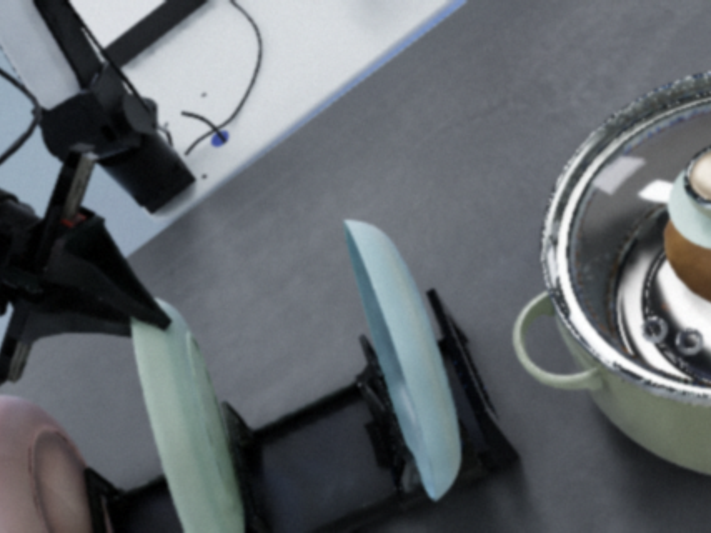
Does the black plate rack @ column 337, row 473 appear closer to the camera than the green plate @ column 160, row 362 in this picture? Write 1 for yes and 0 for no.
0

What's the camera's distance to the pink plate @ column 42, row 497? I need it in centimeters. Use a full sentence.
By my estimate, the pink plate @ column 42, row 497 is 75.6 cm from the camera.

Need depth of the spot at pixel column 413, row 483 from the camera. I need it in centimeters. Use a full sentence.
The camera is separated from the spot at pixel column 413, row 483 by 79.0 cm.

